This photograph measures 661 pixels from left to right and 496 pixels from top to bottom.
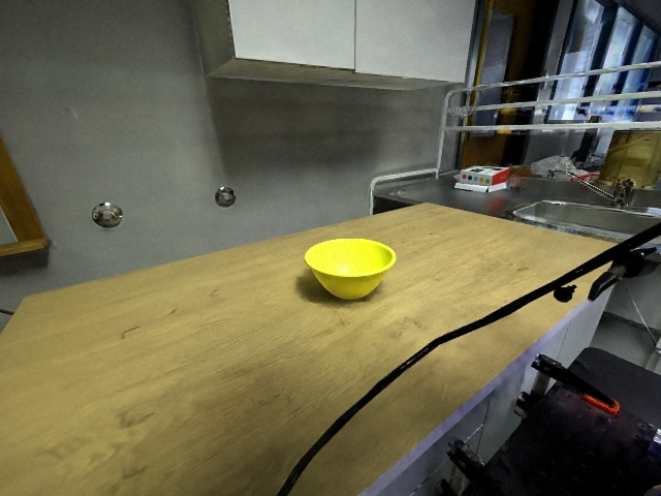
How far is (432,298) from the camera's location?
52.4 centimetres

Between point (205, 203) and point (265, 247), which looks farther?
point (205, 203)

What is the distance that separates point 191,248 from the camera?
1.058 metres

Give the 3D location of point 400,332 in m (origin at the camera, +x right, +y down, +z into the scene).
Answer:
(0.108, 0.131, 0.439)

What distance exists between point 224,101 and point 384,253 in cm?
81.4

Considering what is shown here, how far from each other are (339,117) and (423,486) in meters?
1.261

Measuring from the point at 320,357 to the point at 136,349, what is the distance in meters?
0.276

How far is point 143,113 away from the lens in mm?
858

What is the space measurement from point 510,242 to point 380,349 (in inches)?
22.40

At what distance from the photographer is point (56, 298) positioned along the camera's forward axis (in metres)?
0.565

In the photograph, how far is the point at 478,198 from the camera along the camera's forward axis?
49.05 inches

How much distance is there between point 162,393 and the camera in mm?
348

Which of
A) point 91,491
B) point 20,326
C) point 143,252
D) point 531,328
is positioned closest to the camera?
point 91,491

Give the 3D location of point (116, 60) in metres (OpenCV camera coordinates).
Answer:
(-0.599, -0.524, 0.789)

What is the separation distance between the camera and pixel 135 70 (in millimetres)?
819

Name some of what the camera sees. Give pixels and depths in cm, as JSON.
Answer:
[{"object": "yellow bowl", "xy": [365, 270], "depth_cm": 59.3}, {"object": "box", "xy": [482, 188], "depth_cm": 136.7}]

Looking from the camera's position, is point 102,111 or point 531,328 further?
point 102,111

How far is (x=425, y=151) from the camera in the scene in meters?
1.661
